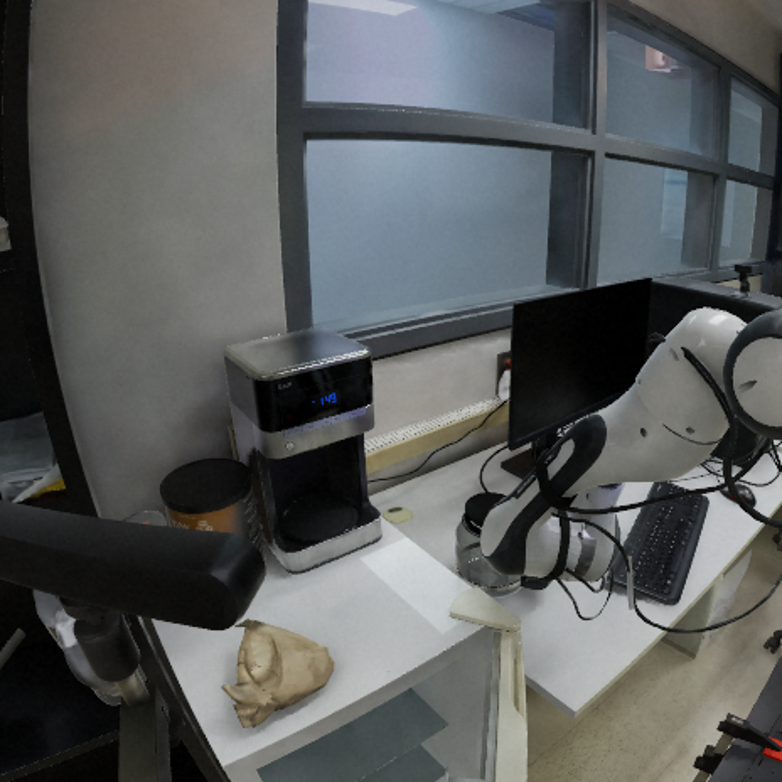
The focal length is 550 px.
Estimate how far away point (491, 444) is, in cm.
167.0
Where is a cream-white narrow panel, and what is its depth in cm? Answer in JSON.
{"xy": [501, 755], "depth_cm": 58.1}
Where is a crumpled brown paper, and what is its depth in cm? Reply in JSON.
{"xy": [295, 674], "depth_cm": 63.5}
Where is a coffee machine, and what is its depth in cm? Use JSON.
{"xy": [317, 481], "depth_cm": 103.9}
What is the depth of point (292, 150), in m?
0.967
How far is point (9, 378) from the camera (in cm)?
66.0
